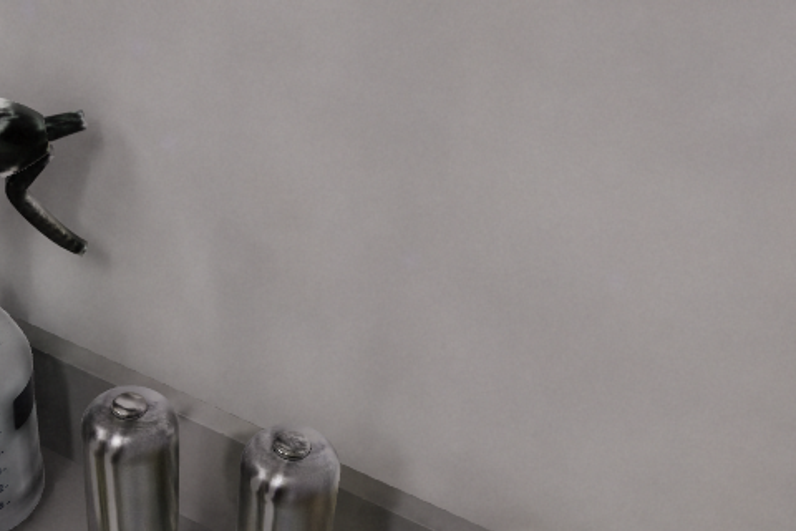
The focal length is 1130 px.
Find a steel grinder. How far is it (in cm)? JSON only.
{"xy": [299, 498], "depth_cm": 53.5}
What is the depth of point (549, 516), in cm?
64.2
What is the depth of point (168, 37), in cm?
59.7
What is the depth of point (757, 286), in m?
0.51
